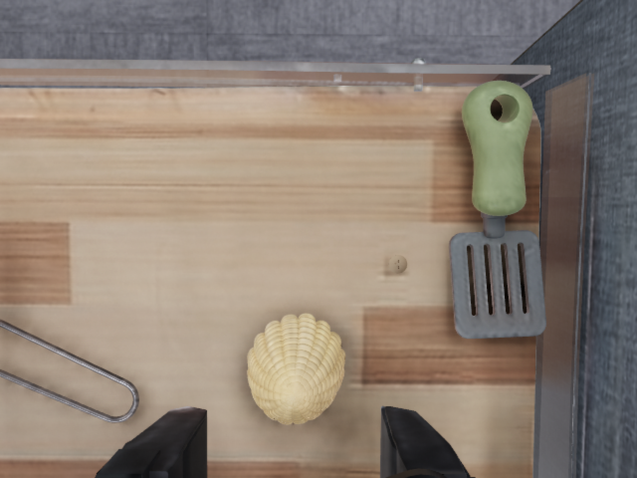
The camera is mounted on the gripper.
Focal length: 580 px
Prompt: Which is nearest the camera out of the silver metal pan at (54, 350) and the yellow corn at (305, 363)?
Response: It's the yellow corn.

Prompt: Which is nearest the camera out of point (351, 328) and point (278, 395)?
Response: It's point (278, 395).

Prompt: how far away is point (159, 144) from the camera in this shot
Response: Its depth is about 214 millimetres.

